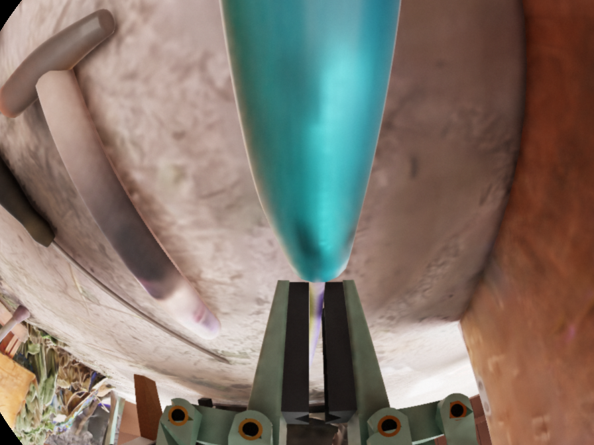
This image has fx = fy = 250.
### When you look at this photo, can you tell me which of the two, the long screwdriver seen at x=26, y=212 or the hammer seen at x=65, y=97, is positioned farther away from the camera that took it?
the long screwdriver

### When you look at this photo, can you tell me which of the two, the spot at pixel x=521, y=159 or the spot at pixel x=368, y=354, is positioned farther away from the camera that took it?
the spot at pixel x=521, y=159

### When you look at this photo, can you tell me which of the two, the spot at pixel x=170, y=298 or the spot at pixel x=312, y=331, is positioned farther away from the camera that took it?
the spot at pixel x=170, y=298

